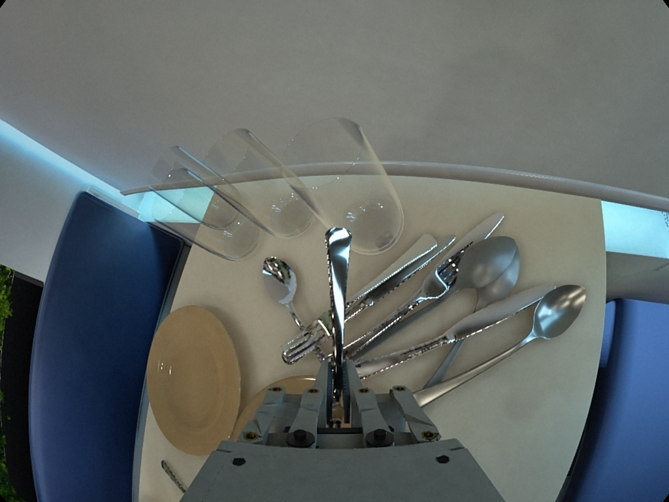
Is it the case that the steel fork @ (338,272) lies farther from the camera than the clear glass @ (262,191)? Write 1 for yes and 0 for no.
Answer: 0
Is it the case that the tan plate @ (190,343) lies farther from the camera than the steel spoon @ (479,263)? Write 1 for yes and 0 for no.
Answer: 1
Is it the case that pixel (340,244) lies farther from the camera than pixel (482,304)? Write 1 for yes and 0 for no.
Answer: 0
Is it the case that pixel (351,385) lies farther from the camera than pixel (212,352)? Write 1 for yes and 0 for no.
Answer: 0
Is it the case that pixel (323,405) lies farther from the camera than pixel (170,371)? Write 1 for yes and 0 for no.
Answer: 0
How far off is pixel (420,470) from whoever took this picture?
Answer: approximately 62 mm
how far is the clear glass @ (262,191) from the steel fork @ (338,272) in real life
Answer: approximately 136 mm
